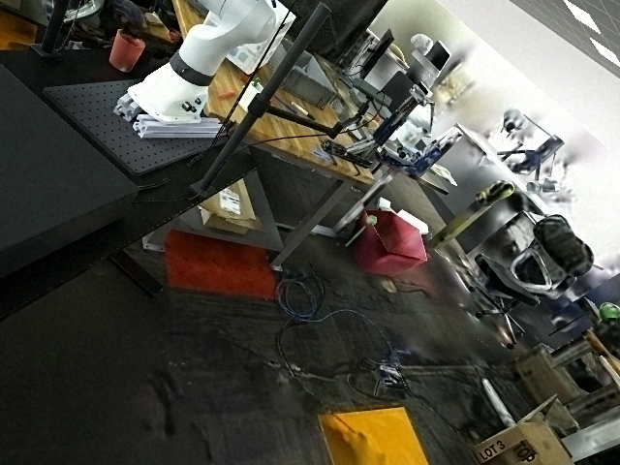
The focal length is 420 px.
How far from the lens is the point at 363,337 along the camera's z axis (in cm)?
246.2

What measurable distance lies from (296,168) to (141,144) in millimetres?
2367

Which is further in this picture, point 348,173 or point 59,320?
point 348,173

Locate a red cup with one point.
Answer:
(121, 50)

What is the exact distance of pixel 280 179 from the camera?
10.259 ft

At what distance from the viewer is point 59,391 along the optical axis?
132.0 centimetres

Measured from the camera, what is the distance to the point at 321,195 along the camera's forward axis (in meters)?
3.369

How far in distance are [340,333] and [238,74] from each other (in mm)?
1445

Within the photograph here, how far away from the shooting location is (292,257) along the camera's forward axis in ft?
8.403

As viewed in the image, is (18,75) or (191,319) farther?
(191,319)

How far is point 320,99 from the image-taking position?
223.8 centimetres

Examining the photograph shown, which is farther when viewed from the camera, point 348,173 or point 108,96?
point 348,173

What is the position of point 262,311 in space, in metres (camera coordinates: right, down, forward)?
(-0.239, 0.393, 2.097)

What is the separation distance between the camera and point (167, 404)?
1.500 metres

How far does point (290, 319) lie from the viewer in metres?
2.184

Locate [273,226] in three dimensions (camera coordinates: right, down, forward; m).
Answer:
(-0.205, -0.035, 2.375)

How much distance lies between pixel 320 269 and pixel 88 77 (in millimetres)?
1760

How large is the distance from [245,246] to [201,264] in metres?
0.357
